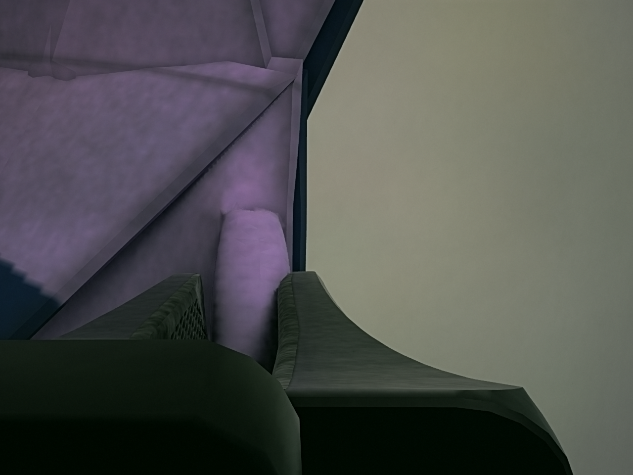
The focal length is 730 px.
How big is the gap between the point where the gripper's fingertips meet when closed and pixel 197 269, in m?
0.018

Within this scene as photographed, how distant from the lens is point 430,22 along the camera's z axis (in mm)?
320

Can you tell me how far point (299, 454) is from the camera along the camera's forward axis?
1.24 inches

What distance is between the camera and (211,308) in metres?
0.117

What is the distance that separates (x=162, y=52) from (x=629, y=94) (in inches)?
12.97

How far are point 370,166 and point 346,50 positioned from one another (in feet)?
0.162

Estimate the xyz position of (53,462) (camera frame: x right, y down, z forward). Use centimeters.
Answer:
(-0.9, 0.8, 2.6)

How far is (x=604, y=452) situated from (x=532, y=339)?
10.8cm

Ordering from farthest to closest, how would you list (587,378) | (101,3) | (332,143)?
(587,378)
(332,143)
(101,3)

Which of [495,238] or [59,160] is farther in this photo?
[495,238]

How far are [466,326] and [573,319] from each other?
0.084 metres

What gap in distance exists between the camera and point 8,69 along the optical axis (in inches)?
6.56

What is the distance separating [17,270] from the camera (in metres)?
0.137

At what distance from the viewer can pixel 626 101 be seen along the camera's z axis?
0.406 metres

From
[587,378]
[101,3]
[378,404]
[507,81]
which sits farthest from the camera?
[587,378]

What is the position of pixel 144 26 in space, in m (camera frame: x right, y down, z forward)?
(-0.036, -0.044, 0.153)

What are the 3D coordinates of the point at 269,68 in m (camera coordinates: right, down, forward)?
(-0.009, -0.034, 0.146)

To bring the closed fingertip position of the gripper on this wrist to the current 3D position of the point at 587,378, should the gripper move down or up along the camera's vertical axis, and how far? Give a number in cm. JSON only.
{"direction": "down", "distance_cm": 6.6}

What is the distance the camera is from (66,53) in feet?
0.519

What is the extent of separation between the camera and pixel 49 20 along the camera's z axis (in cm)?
15.9

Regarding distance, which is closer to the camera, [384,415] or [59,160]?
[384,415]

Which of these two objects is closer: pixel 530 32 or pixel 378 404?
pixel 378 404

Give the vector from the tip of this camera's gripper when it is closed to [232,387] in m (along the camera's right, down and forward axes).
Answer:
(0.008, -0.009, -0.097)

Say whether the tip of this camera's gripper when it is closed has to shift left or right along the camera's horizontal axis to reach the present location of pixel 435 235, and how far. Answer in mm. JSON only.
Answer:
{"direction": "right", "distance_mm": 66}

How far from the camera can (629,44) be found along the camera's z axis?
1.315 feet
